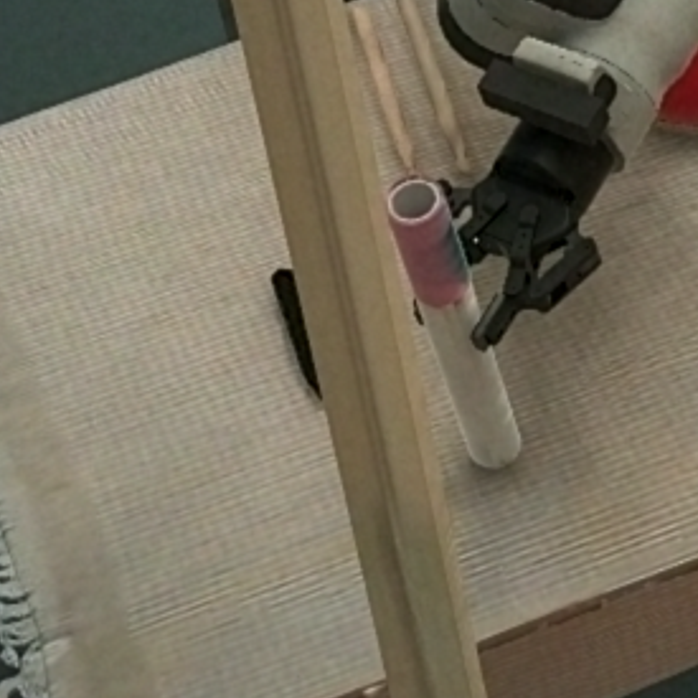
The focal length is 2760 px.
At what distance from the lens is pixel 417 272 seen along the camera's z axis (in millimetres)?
1841

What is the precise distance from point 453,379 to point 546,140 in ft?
0.593

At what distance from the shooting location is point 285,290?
2201mm

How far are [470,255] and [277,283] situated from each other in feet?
0.967

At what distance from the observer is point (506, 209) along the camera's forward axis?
6.368 feet

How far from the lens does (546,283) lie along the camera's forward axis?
74.94 inches

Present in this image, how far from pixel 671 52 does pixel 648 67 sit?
0.075 ft

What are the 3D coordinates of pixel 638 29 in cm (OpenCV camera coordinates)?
(20.6, -22.8, 195.3)

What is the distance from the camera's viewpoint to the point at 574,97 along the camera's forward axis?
1.891 metres

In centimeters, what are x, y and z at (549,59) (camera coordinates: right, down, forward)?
(13.8, -20.0, 189.9)

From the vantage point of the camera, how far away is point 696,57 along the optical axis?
2.180 metres

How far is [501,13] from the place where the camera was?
198.1 centimetres

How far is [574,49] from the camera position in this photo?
1955 mm

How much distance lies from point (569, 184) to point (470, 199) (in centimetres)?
7.6
